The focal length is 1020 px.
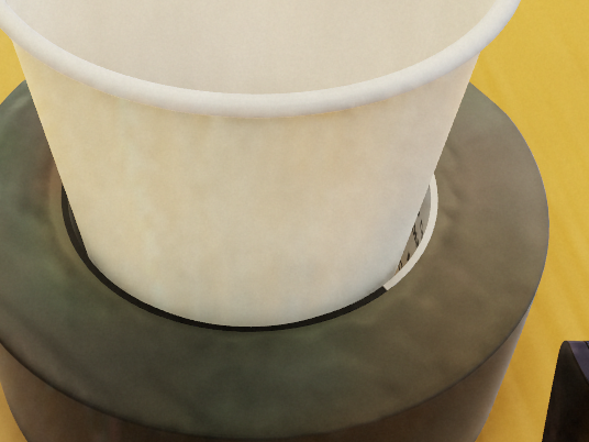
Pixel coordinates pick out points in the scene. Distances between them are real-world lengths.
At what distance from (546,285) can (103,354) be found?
122 mm

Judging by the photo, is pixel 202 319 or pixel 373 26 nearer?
pixel 202 319

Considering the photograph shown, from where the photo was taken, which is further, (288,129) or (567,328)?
(567,328)

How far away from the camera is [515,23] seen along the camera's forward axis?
12.91 inches

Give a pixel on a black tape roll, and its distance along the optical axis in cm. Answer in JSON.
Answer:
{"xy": [298, 390], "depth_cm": 17.9}

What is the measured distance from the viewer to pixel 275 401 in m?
0.178

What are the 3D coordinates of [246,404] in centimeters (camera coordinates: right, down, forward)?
(-0.8, 3.2, 17.7)

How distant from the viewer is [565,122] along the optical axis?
0.298 m

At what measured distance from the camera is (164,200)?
16.0 centimetres

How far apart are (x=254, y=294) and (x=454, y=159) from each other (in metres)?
0.064

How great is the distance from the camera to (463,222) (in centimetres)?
20.9

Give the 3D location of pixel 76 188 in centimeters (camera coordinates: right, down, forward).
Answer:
(-3.8, -0.6, 17.6)

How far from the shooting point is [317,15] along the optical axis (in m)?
0.221

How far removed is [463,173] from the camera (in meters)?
0.219

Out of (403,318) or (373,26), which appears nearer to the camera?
(403,318)

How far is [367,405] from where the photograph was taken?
7.02 inches

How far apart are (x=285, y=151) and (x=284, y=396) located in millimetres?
51

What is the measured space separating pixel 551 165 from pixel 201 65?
108mm
